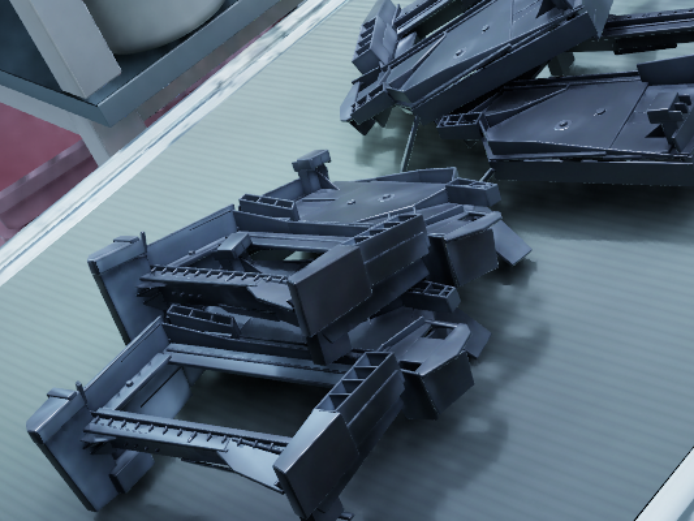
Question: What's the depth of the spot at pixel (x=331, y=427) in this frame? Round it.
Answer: 62 centimeters

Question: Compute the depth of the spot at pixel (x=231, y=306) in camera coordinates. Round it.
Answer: 73 centimeters

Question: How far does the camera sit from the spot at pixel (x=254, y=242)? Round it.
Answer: 79 centimeters

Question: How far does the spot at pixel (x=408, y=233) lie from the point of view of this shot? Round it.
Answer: 68 centimeters

